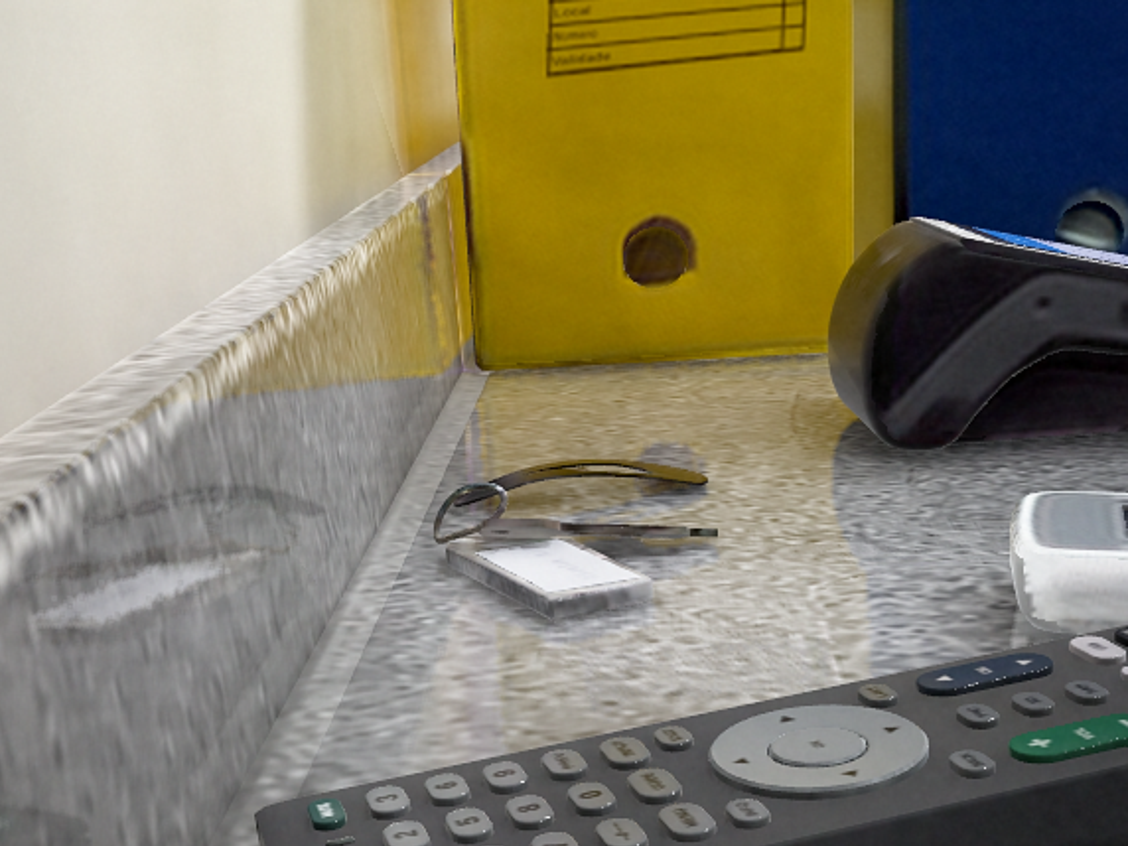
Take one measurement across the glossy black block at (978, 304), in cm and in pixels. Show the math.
Physical span ≈ 6.2 cm
Opposite edges: (978, 228), (978, 443)
Span in the image = 443 - 228 = 215 px
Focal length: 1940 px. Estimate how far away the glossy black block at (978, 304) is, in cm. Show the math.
Depth = focal length · physical span / span in the image = 1940 · 6.2 / 215 = 55.9 cm
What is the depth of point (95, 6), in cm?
34.1
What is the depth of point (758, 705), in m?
0.304
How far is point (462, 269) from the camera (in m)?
0.755
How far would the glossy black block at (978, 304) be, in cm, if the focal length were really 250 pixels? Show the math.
Depth = focal length · physical span / span in the image = 250 · 6.2 / 215 = 7.2 cm
